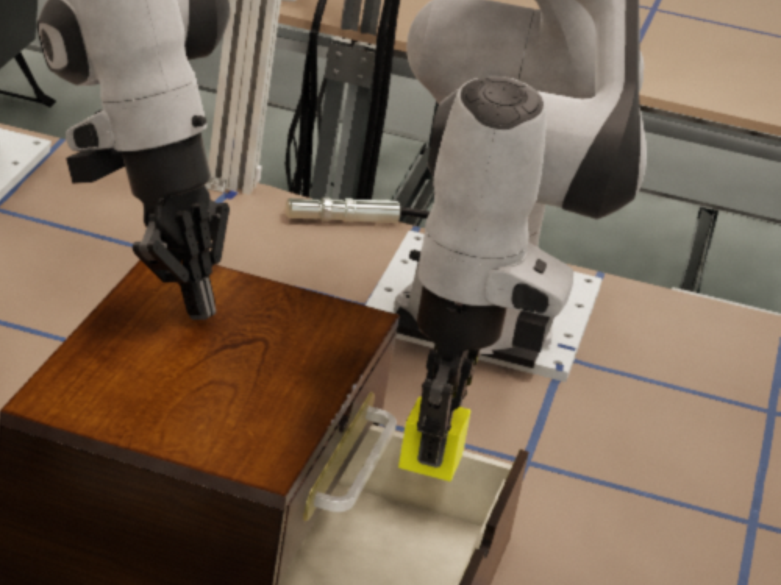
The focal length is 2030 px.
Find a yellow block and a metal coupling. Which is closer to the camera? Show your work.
Yellow block: at (460, 414), depth: about 181.9 cm
Metal coupling: at (299, 211), depth: about 256.3 cm
Comparison: 181.9 < 256.3
Closer to the camera: yellow block
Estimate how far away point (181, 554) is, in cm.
172.5
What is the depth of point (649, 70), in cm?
319.3
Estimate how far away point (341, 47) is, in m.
3.181
